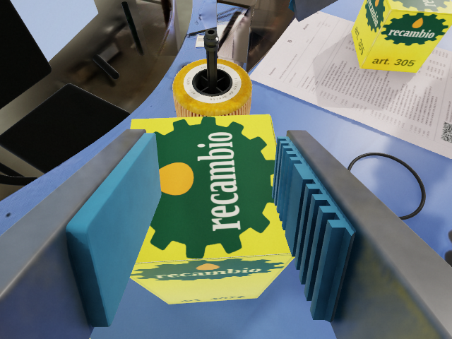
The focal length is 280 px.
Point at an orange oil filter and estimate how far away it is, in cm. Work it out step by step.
Pixel: (192, 90)
Opposite edges: (177, 73), (244, 71)
Size in pixels = √((244 − 177)² + (73 − 71)²) = 67 px
Actual size ≈ 5.7 cm
Depth = focal length × actual size / size in pixels = 280 × 5.7 / 67 = 23.8 cm
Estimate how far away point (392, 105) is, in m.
0.34
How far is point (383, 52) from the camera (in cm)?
35.4
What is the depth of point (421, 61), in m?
0.36
